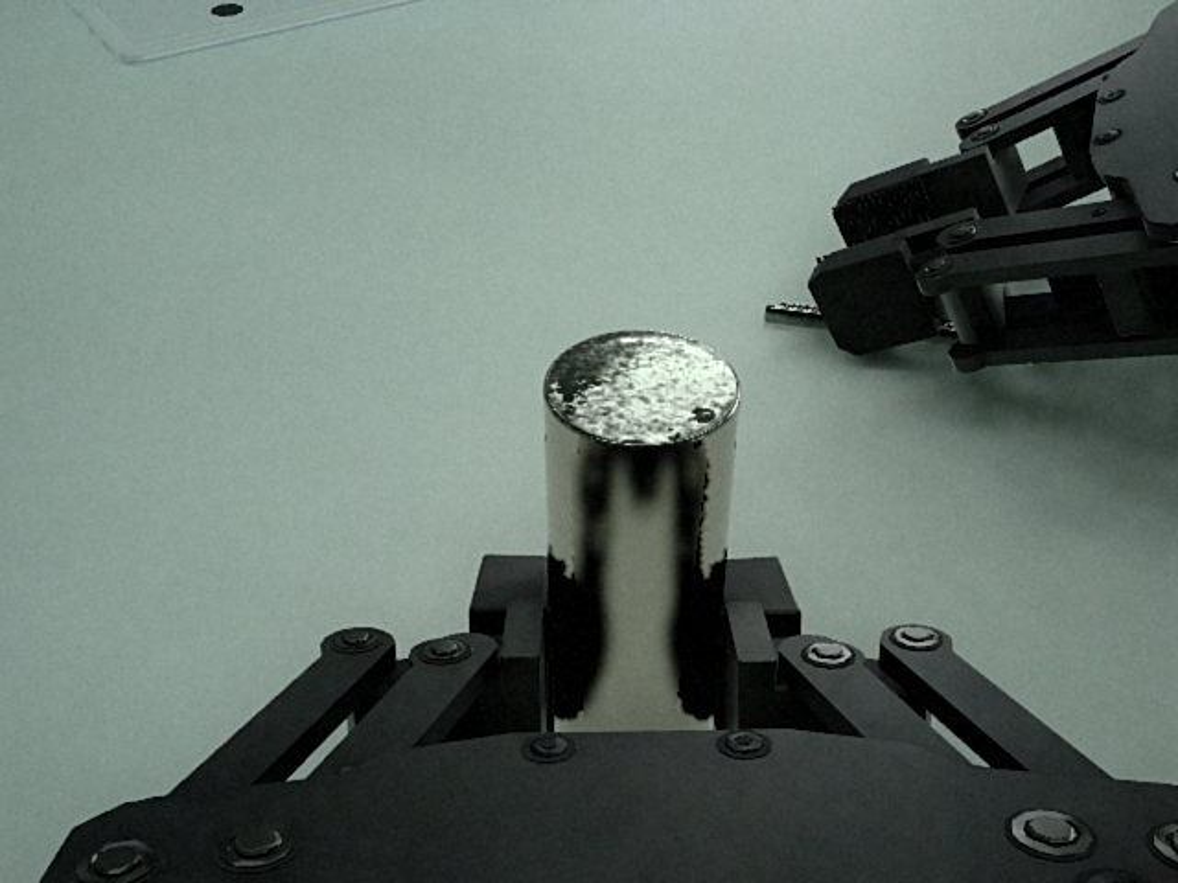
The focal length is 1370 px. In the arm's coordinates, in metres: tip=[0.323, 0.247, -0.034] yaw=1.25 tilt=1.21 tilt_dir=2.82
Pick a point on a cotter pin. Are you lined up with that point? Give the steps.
Cotter pin: pixel (783, 309)
Spot straight below the gripper: (627, 709)
Offset right in the picture ≈ 0.030 m
Offset up in the picture ≈ 0.092 m
Picture right, in the arm's axes = (cos(yaw), sin(yaw)) = (cos(1.25), sin(1.25)) = (0.315, 0.949)
Picture up, in the arm's axes = (-sin(yaw), cos(yaw)) = (-0.949, 0.315)
Move = offset right · picture right + offset up · picture up = 0.030 · (0.315, 0.949) + 0.092 · (-0.949, 0.315) = (-0.078, 0.057) m
Goal = tip + move = (0.323, 0.247) + (-0.078, 0.057) = (0.245, 0.304) m
Length of the move = √((-0.078)² + 0.057²) = 0.097 m
Lined up (within 0.02 m)? 0.097 ≥ 0.02, so no
